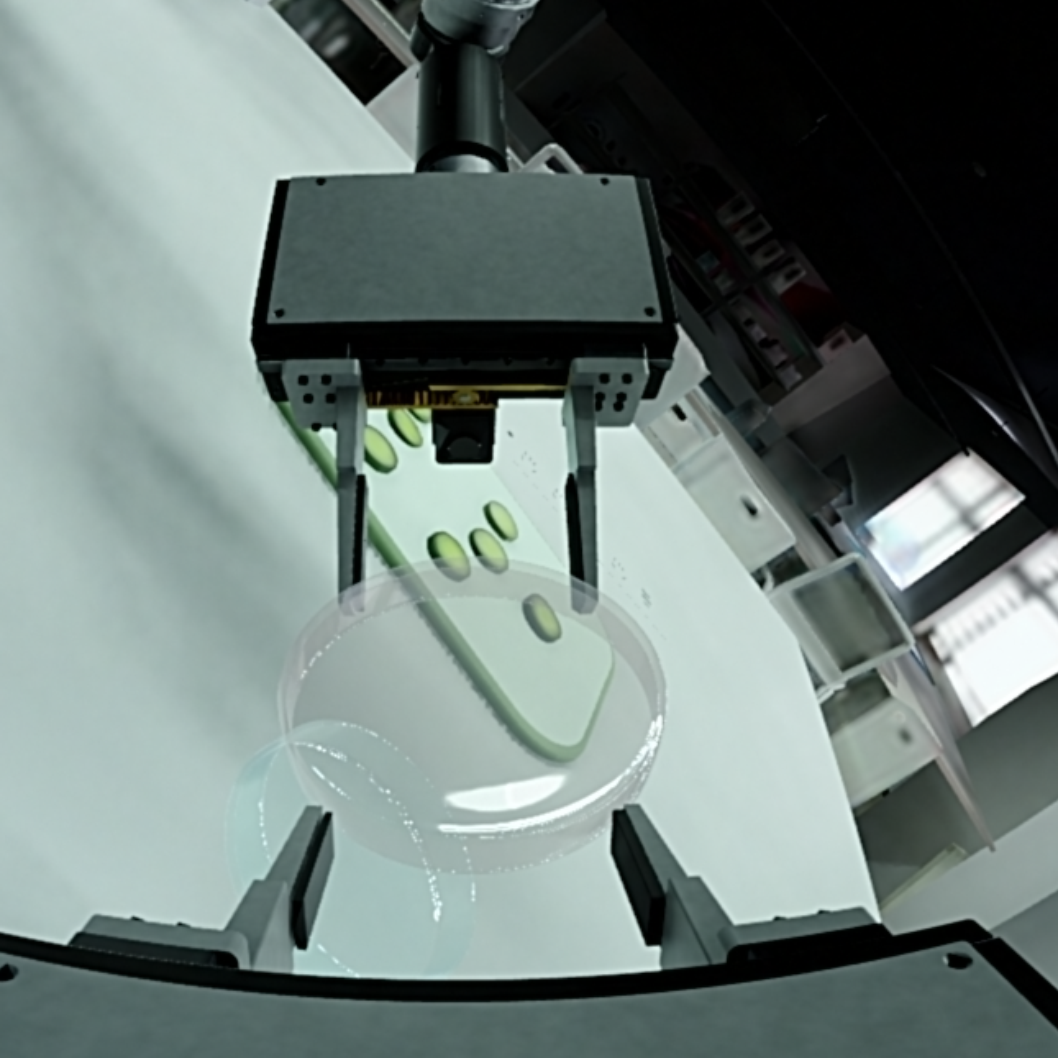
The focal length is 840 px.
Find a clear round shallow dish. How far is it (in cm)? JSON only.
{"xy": [453, 668], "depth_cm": 22.3}
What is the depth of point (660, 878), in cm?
15.2
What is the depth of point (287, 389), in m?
0.290
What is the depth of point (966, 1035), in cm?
7.2
